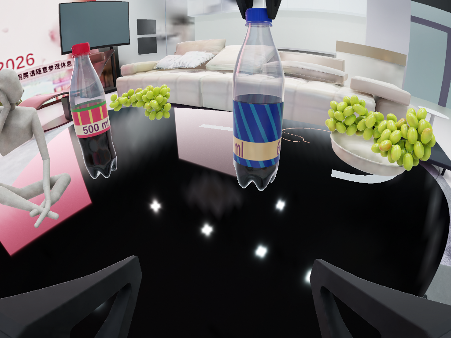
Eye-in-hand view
Q: What left-right and up-down translation of the end effector aligns it with the cola bottle at pixel (258,124), leaving depth alone? In inches, please.
A: 1.4 inches to the right, 2.2 inches up
Q: TCP to the green grapes at pixel (419,147), side/vertical/depth components? In inches, please.
A: 13.3 inches to the right, 1.2 inches up, 8.2 inches forward
Q: Along the approach vector, what's the offset from the TCP to the cola bottle at pixel (258,124)? In inches, please.
A: approximately 6.8 inches
Q: can u tell if point (8,127) is left or right of gripper
A: left
Q: In the gripper's frame, what is the left/right and up/down move toward point (410,117)? In inches, please.
A: 13.0 inches to the right, 3.2 inches up
Q: Need the left-right offset of point (49,173) wrt the fingertips. In inches, please.
A: 11.3 inches to the left
